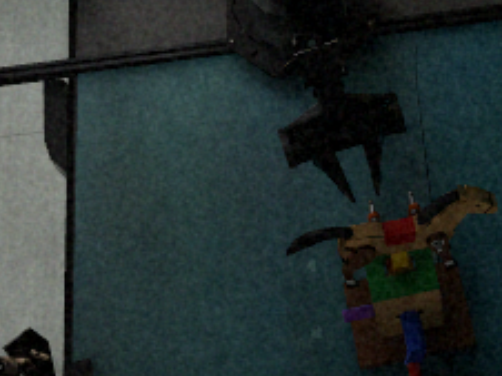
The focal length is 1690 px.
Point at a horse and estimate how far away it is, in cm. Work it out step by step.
Position in the image: (447, 216)
Endpoints: (340, 255), (494, 197)
Size in the image = √((494 − 340)² + (255 − 197)²) = 165 px
Physical size ≈ 18.7 cm
Depth = focal length × physical size ÷ size in the image = 1690 × 18.7 ÷ 165 = 191.5 cm
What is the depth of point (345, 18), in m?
2.277
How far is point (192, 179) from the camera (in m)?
2.240
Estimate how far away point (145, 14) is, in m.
2.397
